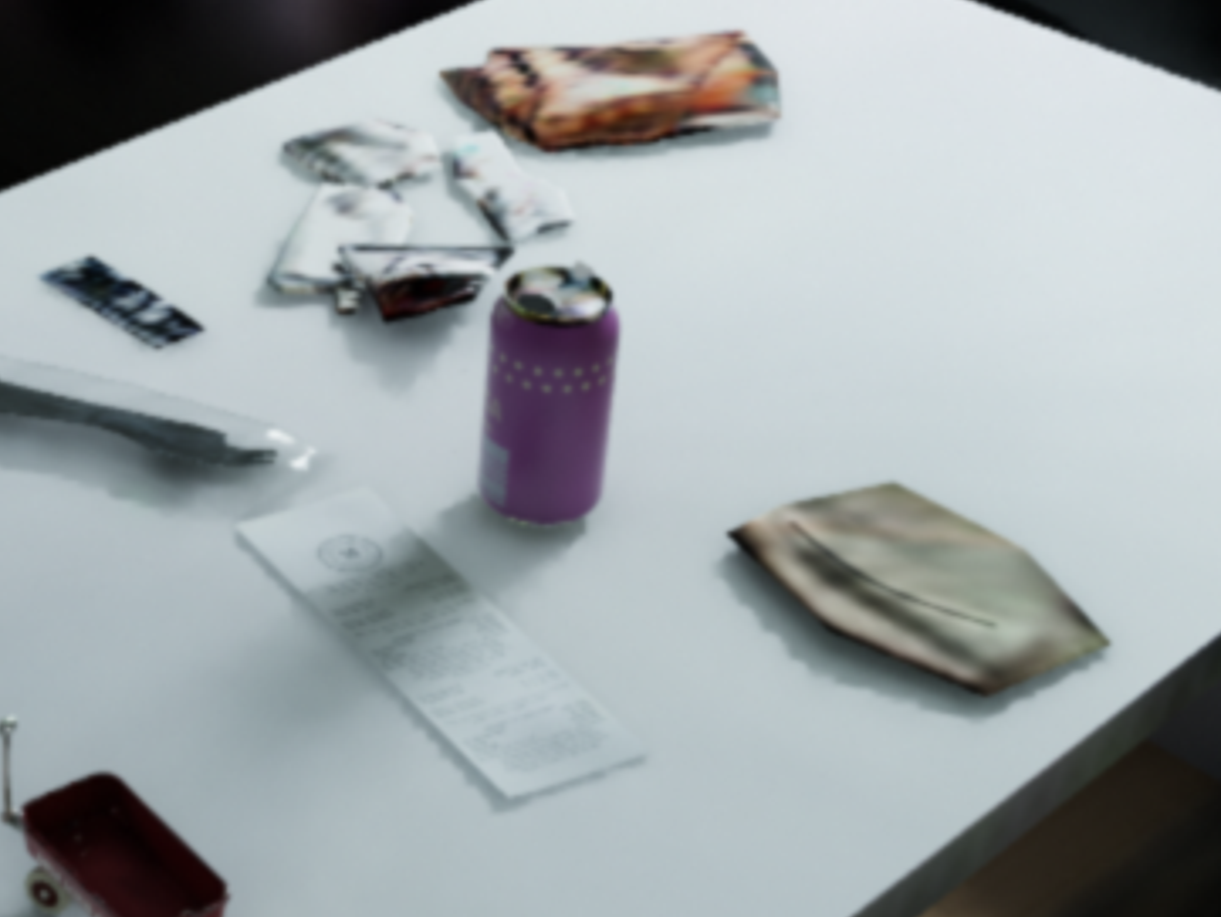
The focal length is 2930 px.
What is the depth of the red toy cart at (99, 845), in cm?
123.6
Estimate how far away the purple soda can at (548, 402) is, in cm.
147.6
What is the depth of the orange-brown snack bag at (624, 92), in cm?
200.0
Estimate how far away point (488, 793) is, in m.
1.314
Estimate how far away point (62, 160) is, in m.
3.137
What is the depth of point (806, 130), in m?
1.903
